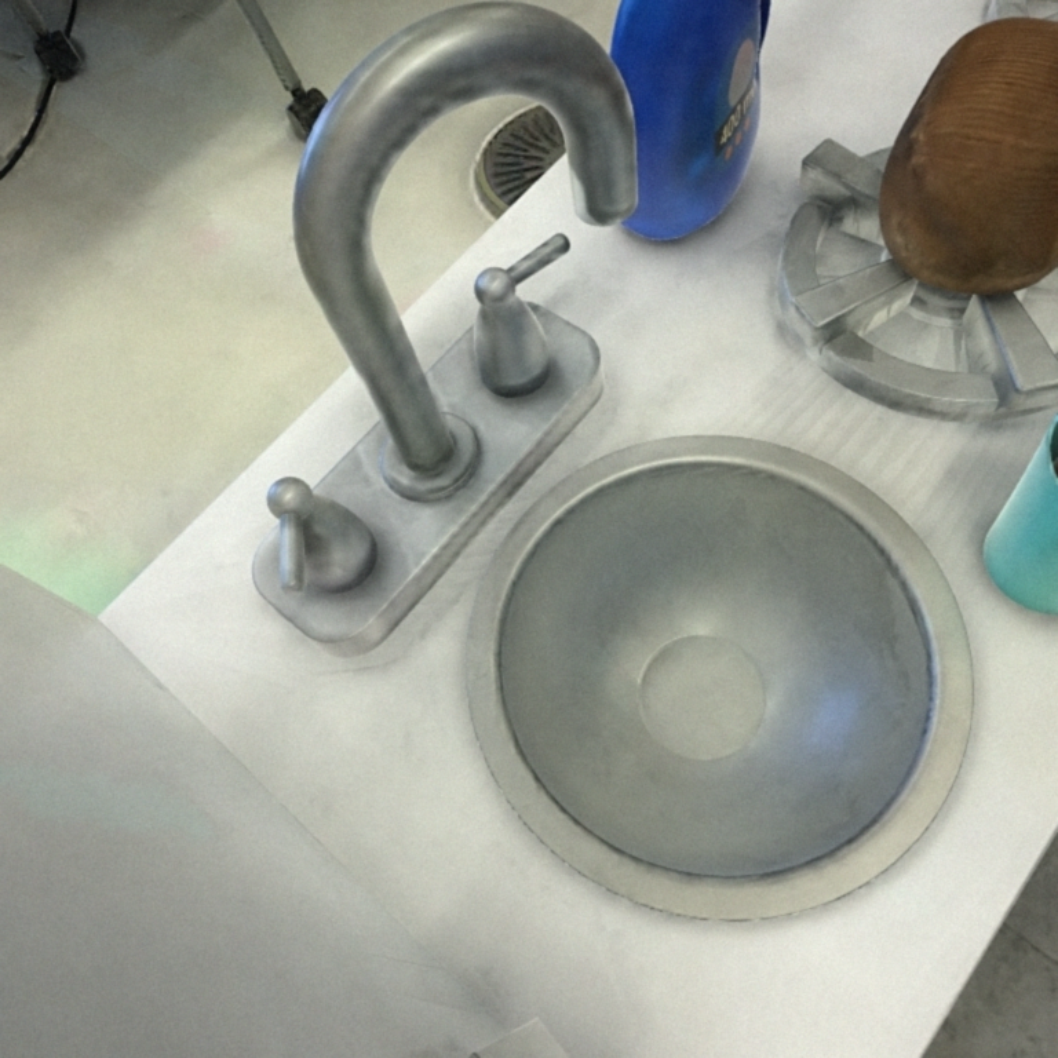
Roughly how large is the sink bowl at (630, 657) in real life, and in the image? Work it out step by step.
Physical size: about 16.3 cm
Edges: (465, 678), (973, 678)
Apparent size = 973 - 465 = 508 px
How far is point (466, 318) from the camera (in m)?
0.363
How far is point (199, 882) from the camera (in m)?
0.162
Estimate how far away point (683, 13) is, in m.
0.280
